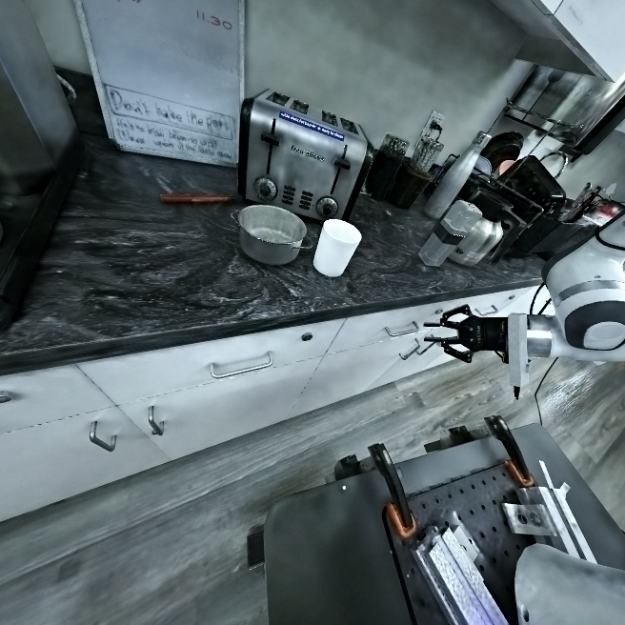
Input: Which is closer to where the photo was taken from, the cupboard door at <341, 365> or the surface at <43, 120>?
Output: surface at <43, 120>
Input: How far is the cupboard door at <341, 365> to the cabinet door at <218, 413>? Give it in centimeters. Just the number.
Output: 35.1
Input: Depth of the cabinet door at <218, 413> from the viewer? Give it in centimeters. Just the number.
Output: 63.6
Input: Can you see whether the surface at <575, 149> or the white mug at <338, 242> is farther from the camera?
Output: surface at <575, 149>
Input: Find out if the surface at <107, 471> is farther than 40 centimeters from the camera
Reply YES or NO.
Output: YES
